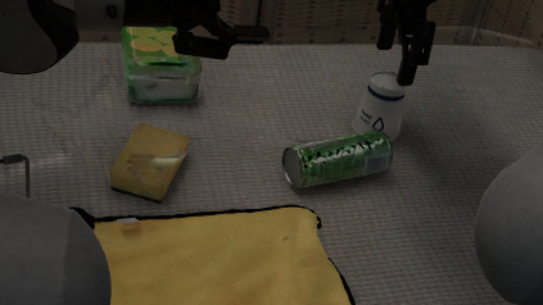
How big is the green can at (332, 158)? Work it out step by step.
Real size ≈ 14.9 cm
Edge pixels: (282, 168), (392, 148)
Apparent size = sqrt((392 - 282)^2 + (168 - 148)^2) = 112 px
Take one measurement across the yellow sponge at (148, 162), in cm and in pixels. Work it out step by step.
Real size ≈ 7.3 cm
Edge pixels: (123, 149), (174, 176)
Apparent size = sqrt((174 - 123)^2 + (176 - 149)^2) = 58 px
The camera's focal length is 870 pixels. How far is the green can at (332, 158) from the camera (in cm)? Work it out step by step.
Distance from the camera = focal length * real size / apparent size = 870 * 14.9 / 112 = 115.7 cm
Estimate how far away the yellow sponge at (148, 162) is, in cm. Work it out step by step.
Distance from the camera = focal length * real size / apparent size = 870 * 7.3 / 58 = 109.5 cm
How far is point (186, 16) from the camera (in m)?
0.928
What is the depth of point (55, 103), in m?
1.175
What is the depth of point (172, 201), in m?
1.070
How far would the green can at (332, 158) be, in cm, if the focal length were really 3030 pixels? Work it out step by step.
Distance from the camera = focal length * real size / apparent size = 3030 * 14.9 / 112 = 403.1 cm
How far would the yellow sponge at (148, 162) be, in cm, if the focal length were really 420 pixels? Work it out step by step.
Distance from the camera = focal length * real size / apparent size = 420 * 7.3 / 58 = 52.9 cm
